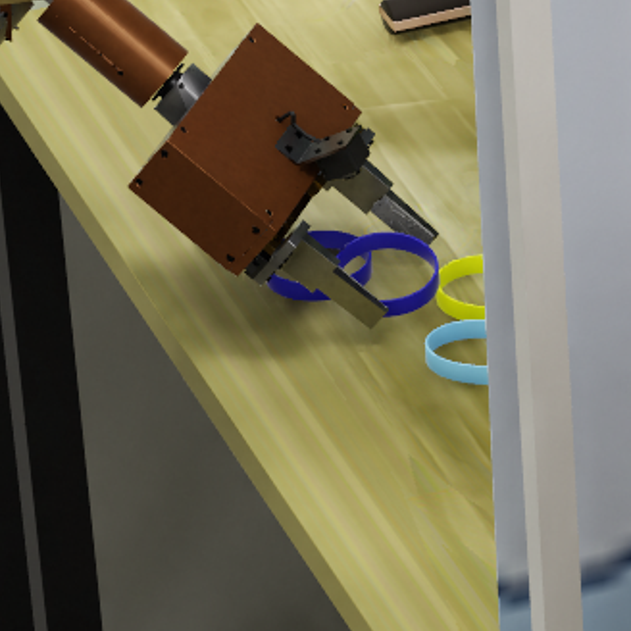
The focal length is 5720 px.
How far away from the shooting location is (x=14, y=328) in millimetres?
3890

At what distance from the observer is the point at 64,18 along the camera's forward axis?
332.5cm

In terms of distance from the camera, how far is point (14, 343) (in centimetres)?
390.1

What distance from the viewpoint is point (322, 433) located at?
3.24 metres

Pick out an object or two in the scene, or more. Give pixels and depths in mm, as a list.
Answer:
- dark blue wristband (401, 306): 3333 mm
- light blue wristband (470, 329): 3319 mm

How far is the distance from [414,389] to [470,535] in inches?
6.53

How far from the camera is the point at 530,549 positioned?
275.2 centimetres

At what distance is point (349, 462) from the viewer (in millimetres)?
3209

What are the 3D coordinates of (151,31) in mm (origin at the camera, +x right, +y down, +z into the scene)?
(-96, -165, 3332)

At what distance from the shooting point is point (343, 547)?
123.26 inches

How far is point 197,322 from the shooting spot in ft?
11.03

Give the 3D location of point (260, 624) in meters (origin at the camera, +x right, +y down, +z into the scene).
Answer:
(-0.043, 0.240, 4.453)
